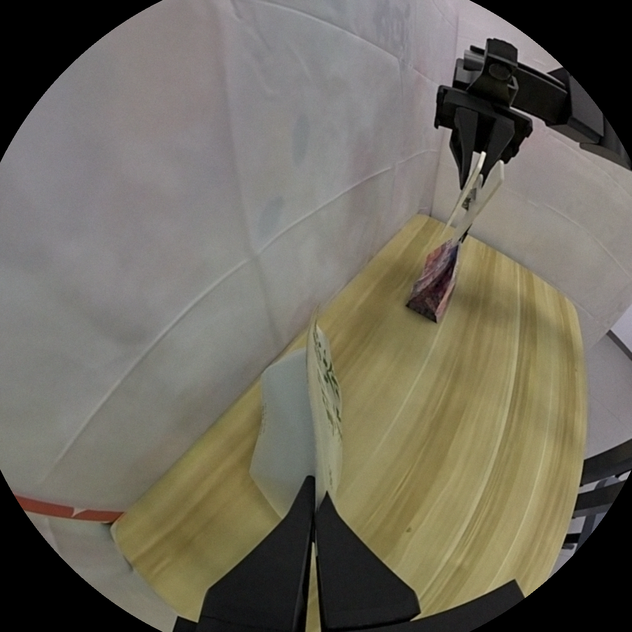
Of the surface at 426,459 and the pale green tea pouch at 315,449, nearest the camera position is the pale green tea pouch at 315,449.
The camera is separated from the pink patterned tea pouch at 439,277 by 33.9 centimeters.
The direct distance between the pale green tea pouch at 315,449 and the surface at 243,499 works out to 22.9 centimeters.
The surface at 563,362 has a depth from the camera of 32.1 centimeters.
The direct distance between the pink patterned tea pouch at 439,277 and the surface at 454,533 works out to 36.9 centimeters.
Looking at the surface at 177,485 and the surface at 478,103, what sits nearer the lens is the surface at 478,103.
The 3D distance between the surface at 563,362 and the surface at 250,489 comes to 63.1 centimeters.
